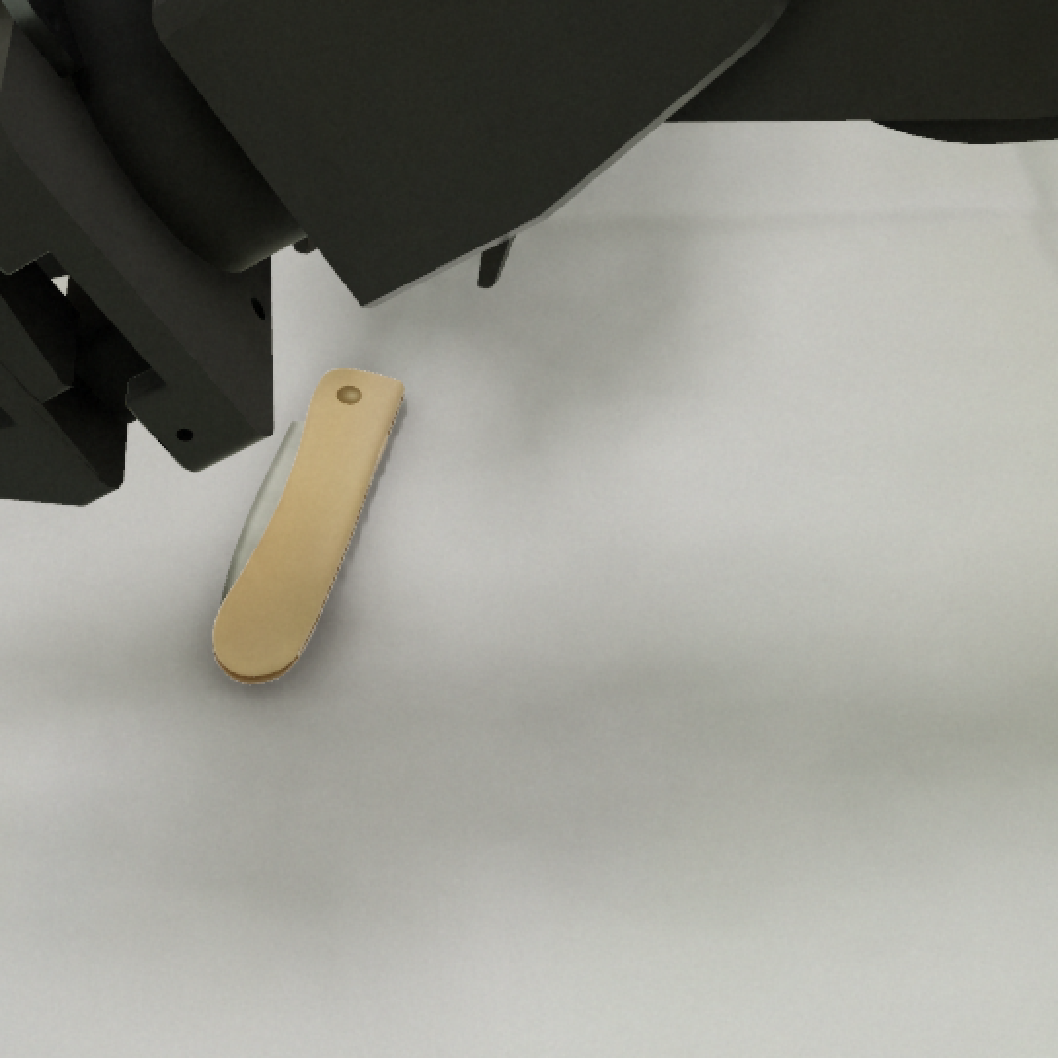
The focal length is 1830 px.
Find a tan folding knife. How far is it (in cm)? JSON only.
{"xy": [295, 566], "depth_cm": 44.1}
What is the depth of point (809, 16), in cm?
25.2
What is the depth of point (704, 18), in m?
0.241
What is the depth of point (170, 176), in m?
0.264
